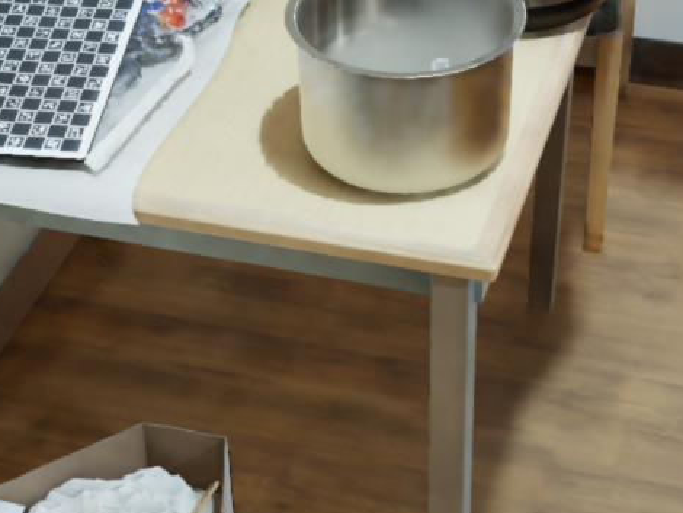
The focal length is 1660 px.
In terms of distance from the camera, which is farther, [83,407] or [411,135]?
[83,407]

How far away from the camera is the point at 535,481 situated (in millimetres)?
2426

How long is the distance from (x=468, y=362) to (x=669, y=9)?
1.588 meters

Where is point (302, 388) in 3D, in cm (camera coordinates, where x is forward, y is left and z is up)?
(259.4, 6.0, -20.6)

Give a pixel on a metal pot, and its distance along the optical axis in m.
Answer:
(366,51), 1.819 m

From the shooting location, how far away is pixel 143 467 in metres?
1.865

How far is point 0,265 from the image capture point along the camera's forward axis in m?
2.640

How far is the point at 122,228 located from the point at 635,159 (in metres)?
1.491

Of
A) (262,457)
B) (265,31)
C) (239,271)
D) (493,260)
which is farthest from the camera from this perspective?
(239,271)

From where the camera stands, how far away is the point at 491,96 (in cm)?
165.1

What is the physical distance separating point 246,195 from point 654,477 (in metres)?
0.991

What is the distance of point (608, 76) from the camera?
261.1 centimetres

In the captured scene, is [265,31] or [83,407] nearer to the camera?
[265,31]

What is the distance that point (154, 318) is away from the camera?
2.735 metres

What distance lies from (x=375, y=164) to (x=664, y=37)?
1.647 metres

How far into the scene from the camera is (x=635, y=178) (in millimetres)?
3003

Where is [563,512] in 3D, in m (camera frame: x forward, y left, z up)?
(2.378, -0.317, -0.366)

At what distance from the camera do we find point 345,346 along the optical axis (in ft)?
8.755
